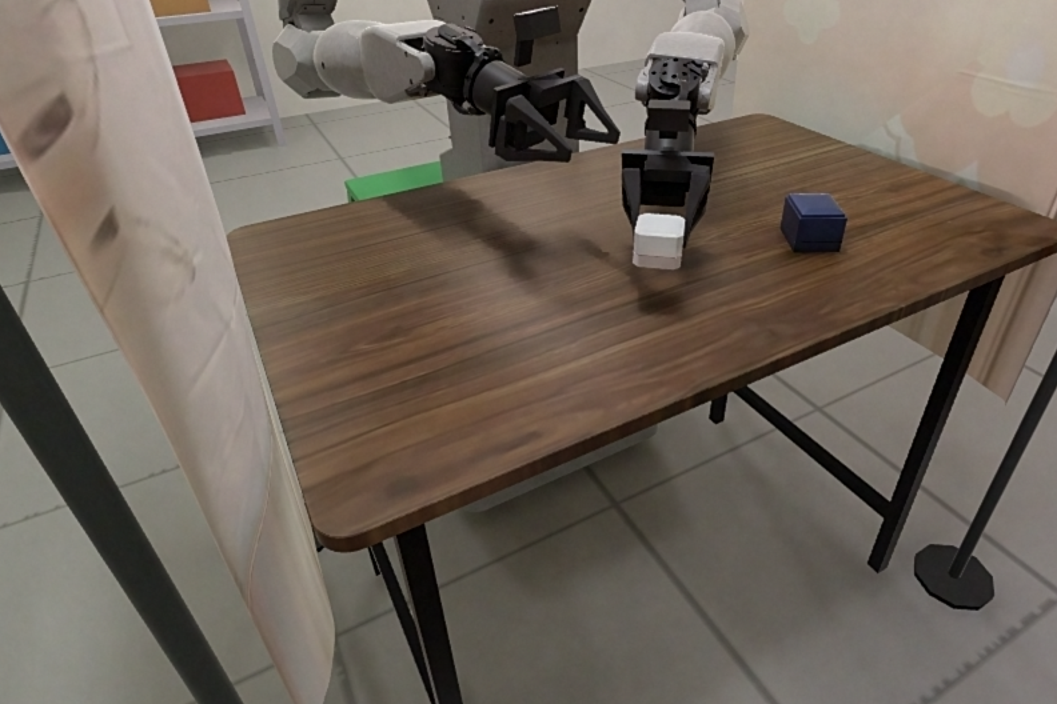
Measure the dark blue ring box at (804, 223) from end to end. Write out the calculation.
Physical size ≈ 8.5 cm
Endpoints: (781, 223), (845, 223)
Apparent size = 845 - 781 = 64 px
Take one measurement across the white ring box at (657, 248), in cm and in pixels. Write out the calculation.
Physical size ≈ 5.8 cm
Endpoints: (656, 267), (660, 214)
Apparent size = √((660 - 656)² + (267 - 214)²) = 53 px
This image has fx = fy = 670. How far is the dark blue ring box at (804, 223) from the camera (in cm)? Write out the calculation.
Distance from the camera = focal length × physical size / apparent size = 670 × 8.5 / 64 = 89.0 cm
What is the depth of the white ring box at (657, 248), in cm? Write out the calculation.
Distance from the camera = focal length × physical size / apparent size = 670 × 5.8 / 53 = 73.3 cm
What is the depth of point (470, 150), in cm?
114.0
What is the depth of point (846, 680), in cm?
112.4
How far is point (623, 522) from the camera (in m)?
1.40
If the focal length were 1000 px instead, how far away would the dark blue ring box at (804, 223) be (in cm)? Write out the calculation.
Distance from the camera = focal length × physical size / apparent size = 1000 × 8.5 / 64 = 132.8 cm
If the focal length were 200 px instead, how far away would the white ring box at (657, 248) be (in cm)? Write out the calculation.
Distance from the camera = focal length × physical size / apparent size = 200 × 5.8 / 53 = 21.9 cm
